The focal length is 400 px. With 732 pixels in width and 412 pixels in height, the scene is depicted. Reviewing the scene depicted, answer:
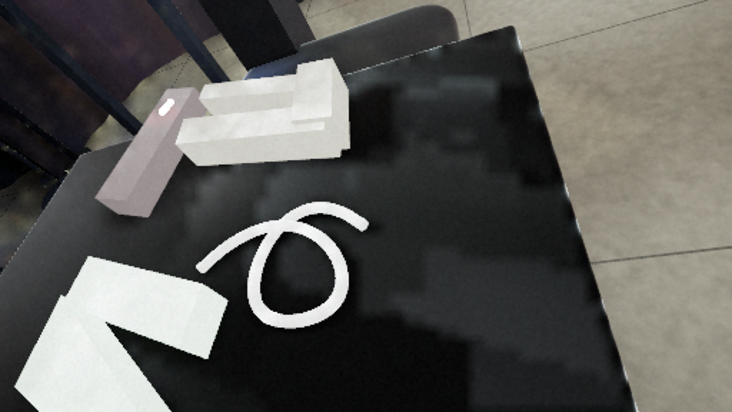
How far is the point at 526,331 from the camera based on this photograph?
0.718 ft

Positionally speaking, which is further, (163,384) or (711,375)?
(711,375)

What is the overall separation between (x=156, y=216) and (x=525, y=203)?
1.157 ft

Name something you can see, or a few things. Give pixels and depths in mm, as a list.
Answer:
- u-shaped block (290,122): 360 mm
- long rectangular block (150,148): 439 mm
- v-shaped block (70,382): 270 mm

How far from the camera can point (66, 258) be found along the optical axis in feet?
1.397

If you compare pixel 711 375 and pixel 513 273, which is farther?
pixel 711 375

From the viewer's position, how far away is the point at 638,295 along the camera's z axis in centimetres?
59.0

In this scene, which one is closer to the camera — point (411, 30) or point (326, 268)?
point (326, 268)

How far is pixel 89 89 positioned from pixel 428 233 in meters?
1.522

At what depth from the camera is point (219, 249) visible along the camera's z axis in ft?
1.098

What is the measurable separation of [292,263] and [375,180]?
0.307ft

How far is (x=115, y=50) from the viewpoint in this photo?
1699 mm

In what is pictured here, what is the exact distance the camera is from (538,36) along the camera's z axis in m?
1.015

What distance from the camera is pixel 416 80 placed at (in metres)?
0.387

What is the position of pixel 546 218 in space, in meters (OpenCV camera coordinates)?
(0.115, 0.008, 0.254)

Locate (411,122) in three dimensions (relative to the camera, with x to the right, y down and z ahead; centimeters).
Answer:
(4.0, -7.4, 35.4)

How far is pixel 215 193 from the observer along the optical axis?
1.303 ft

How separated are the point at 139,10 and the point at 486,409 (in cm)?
198.6
